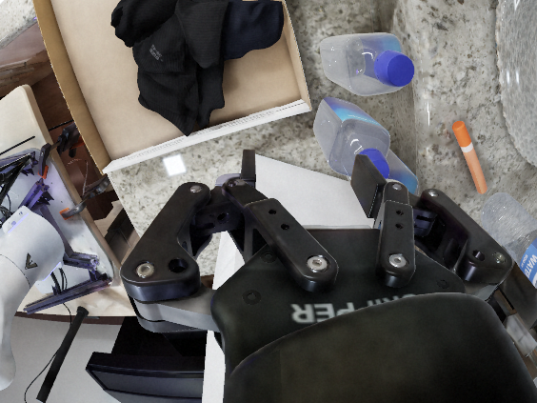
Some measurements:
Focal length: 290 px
the black socks at (150, 0) camera depth:
27.8 cm.
the clear bottle at (356, 53) left-right relation to gripper:
Right.
TCP lateral offset to the placemat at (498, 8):
Right by 24.8 cm.
end effector lateral offset to the clear water bottle at (507, 215):
Right by 30.1 cm.
the navy sock at (248, 22) distance from fingertips:
20.9 cm.
left or right from the jaws to pixel (185, 115):
Left.
